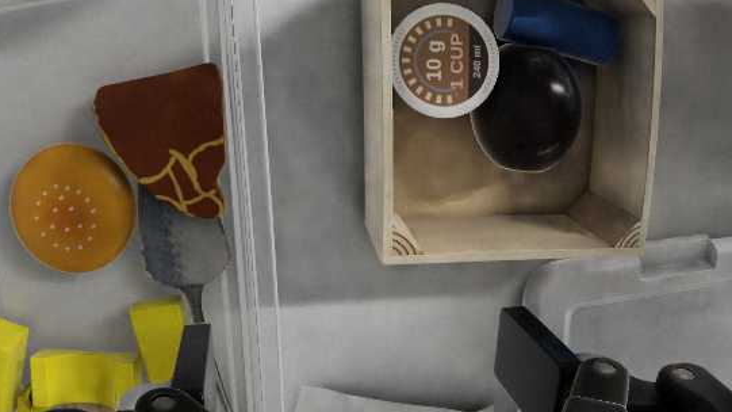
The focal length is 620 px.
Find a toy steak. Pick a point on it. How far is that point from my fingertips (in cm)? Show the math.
Where the fingertips would meet: at (352, 336), depth ≈ 17.4 cm
Toy steak: at (172, 115), depth ≈ 28.8 cm
Ahead = object depth - fingertip depth = 28.8 - 17.4 = 11.4 cm
Right of the fingertips ≈ -7.2 cm
Down from the fingertips ≈ -9.8 cm
Distance = √(ahead² + right² + down²) = √(11.4² + (-7.2)² + (-9.8)²) = 16.7 cm
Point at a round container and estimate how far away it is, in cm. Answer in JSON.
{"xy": [458, 77], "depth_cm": 24.9}
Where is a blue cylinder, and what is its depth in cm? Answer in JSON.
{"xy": [558, 33], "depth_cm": 25.4}
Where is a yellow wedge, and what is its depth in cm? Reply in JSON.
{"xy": [0, 381], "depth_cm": 32.9}
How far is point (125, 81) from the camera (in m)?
0.283
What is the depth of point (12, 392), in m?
0.349
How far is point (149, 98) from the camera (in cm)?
28.6
